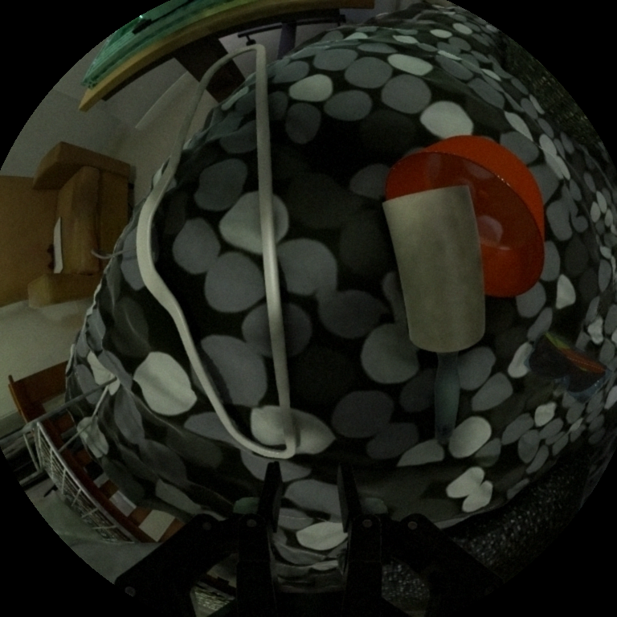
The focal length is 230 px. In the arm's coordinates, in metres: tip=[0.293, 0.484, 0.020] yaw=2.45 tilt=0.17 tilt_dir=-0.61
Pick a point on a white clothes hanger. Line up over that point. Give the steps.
White clothes hanger: pixel (144, 244)
Going straight down, the gripper lands at: (323, 407)
Error right in the picture: about -0.166 m
Error up in the picture: about 0.141 m
Picture right, in the arm's axes = (cos(yaw), sin(yaw)) = (cos(2.45), sin(2.45)) = (-0.770, 0.638)
Picture up, in the arm's axes = (-sin(yaw), cos(yaw)) = (-0.638, -0.770)
Move = error right * picture right + error up * picture up = -0.166 * (-0.770, 0.638) + 0.141 * (-0.638, -0.770) = (0.038, -0.214) m
New position = tip + move = (0.293, 0.484) + (0.038, -0.214) = (0.331, 0.270) m
Distance to move = sqrt(0.038^2 + (-0.214)^2) = 0.217 m
Lined up before moving (within 0.02 m)? 0.217 >= 0.02, so no
